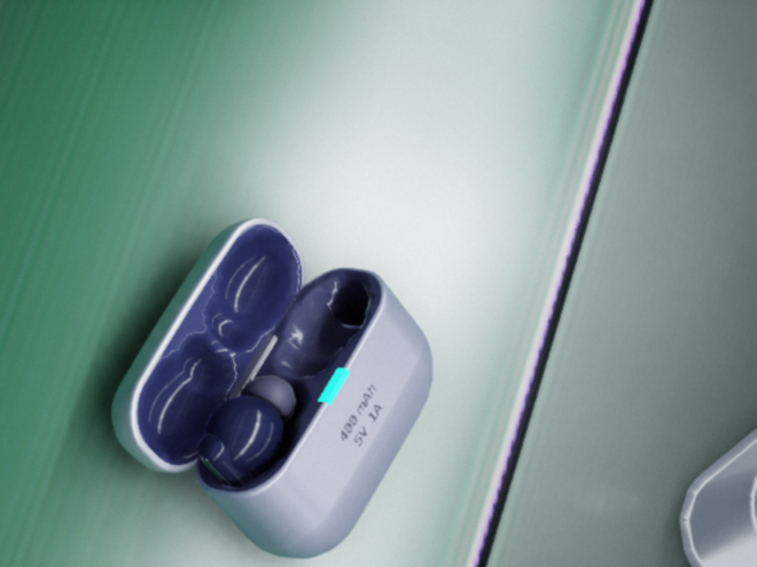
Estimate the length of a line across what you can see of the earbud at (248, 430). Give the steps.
Actual size ~ 2.4 cm
Edges: (210, 469), (292, 387)
Apparent size = sqrt((292 - 210)**2 + (469 - 387)**2) = 116 px
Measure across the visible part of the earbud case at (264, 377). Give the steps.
Actual size ~ 5.6 cm
Edges: (162, 314), (394, 458)
Apparent size = sqrt((394 - 162)**2 + (458 - 314)**2) = 273 px
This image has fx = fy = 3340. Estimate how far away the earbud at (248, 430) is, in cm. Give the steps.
Distance from the camera = focal length * actual size / apparent size = 3340 * 2.4 / 116 = 69.1 cm
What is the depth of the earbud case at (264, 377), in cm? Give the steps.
Distance from the camera = focal length * actual size / apparent size = 3340 * 5.6 / 273 = 68.5 cm
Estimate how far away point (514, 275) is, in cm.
72.7
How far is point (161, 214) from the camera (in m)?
0.70
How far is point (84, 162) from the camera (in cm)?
69.4
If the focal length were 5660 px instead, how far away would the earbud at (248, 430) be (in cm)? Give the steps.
Distance from the camera = focal length * actual size / apparent size = 5660 * 2.4 / 116 = 117.1 cm
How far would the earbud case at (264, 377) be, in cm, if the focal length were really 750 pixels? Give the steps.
Distance from the camera = focal length * actual size / apparent size = 750 * 5.6 / 273 = 15.4 cm
